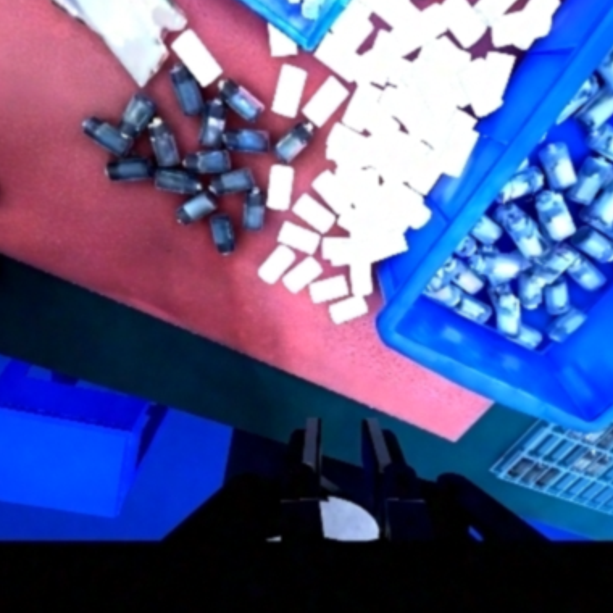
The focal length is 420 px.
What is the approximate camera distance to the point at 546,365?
0.31 metres

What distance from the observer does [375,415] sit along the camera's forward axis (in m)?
0.37

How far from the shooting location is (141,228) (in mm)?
271

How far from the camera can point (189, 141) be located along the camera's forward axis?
0.24 meters

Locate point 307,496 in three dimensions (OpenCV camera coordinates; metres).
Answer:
(0.001, 0.062, 0.147)

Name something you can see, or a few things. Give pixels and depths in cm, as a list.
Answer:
- white cylinder [467,16]: 19.4 cm
- irregular flat scrap [162,18]: 20.4 cm

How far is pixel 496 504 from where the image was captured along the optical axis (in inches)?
5.55

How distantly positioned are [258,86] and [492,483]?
1.335 feet

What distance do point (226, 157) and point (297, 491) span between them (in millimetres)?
178

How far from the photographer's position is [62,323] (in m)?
0.31

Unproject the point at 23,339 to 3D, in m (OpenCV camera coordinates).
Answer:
(-0.210, 0.023, 0.322)

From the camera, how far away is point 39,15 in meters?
0.21

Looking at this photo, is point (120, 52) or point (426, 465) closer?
point (120, 52)

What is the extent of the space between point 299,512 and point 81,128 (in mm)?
233

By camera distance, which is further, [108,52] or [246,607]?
[108,52]

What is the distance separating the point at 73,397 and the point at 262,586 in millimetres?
938

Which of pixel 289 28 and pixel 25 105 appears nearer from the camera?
pixel 289 28

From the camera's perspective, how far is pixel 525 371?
0.923 ft
